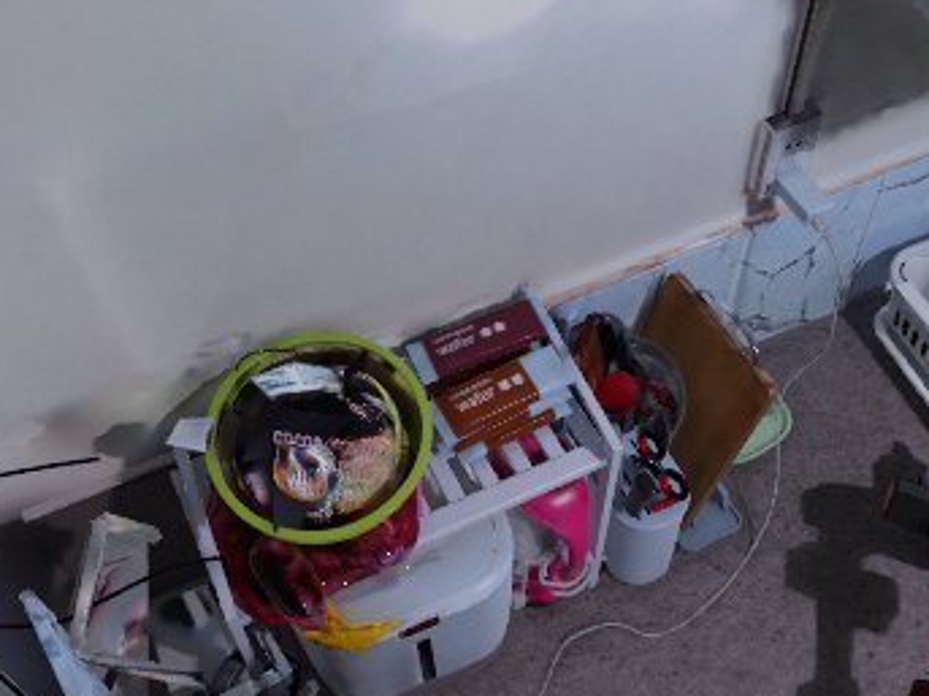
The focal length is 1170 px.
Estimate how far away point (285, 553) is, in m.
1.236
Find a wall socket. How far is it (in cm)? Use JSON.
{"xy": [789, 134], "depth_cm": 140.7}
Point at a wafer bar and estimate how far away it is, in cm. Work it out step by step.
Position in the image: (475, 334)
Opposite edges: (414, 366), (547, 313)
Size in pixels = √((547 − 414)² + (366 − 313)²) = 143 px
Physical size ≈ 17.2 cm
Depth = focal length × physical size / size in pixels = 1170 × 17.2 / 143 = 140.7 cm
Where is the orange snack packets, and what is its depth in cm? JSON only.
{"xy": [513, 383], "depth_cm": 131.7}
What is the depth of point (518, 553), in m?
1.504
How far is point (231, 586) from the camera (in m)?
1.264
